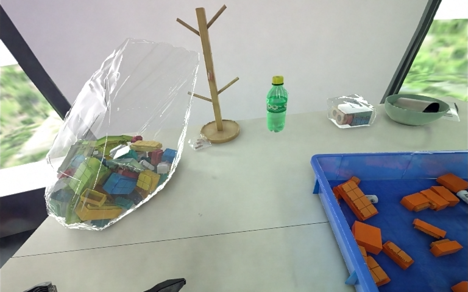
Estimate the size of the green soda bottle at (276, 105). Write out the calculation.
True size ~ 13.6 cm
Edge pixels: (273, 130), (279, 84)
Size in pixels = sqrt((279 - 273)**2 + (130 - 84)**2) = 46 px
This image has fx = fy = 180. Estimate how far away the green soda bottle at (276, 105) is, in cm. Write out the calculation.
Distance = focal length * true size / size in pixels = 180 * 13.6 / 46 = 53.2 cm
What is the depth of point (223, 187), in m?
0.398
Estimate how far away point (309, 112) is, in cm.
64.6
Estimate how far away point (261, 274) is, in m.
0.259
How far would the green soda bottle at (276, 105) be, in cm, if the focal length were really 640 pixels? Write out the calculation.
Distance = focal length * true size / size in pixels = 640 * 13.6 / 46 = 189.2 cm
